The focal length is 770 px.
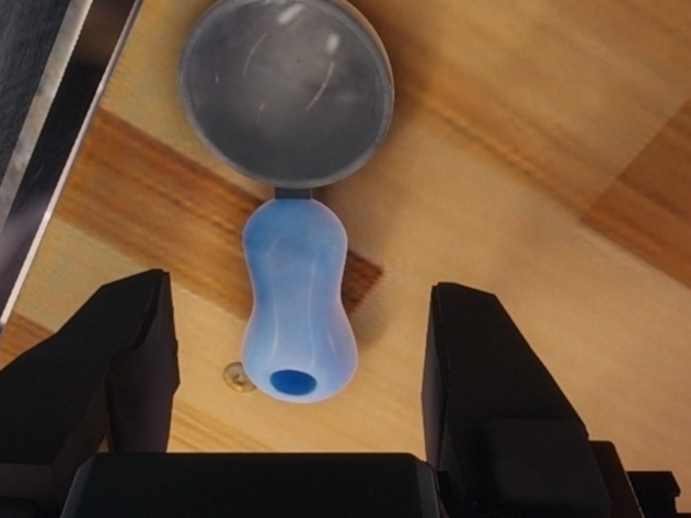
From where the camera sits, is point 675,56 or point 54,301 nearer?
point 675,56

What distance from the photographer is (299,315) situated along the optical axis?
14.2cm

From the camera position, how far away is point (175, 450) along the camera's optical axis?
0.635ft

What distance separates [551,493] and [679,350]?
0.274 ft

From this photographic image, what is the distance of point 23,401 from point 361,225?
2.99 inches

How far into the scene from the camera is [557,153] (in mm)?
139

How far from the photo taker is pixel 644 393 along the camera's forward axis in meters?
0.164

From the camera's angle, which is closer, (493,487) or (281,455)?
(281,455)

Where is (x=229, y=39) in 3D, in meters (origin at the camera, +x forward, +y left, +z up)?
(0.129, 0.020, 0.037)

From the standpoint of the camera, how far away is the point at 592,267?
150 millimetres

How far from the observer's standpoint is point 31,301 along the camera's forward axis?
6.87 inches

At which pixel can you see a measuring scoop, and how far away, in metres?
(283, 45), 0.132 metres

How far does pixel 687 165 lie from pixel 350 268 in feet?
0.214

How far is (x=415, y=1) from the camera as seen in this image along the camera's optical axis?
128 millimetres

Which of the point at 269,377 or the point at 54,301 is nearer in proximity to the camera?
the point at 269,377

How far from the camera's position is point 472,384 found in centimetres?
10.6

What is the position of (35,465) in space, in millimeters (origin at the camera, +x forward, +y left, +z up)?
(84, 34, -22)

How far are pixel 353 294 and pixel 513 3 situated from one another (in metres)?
0.066
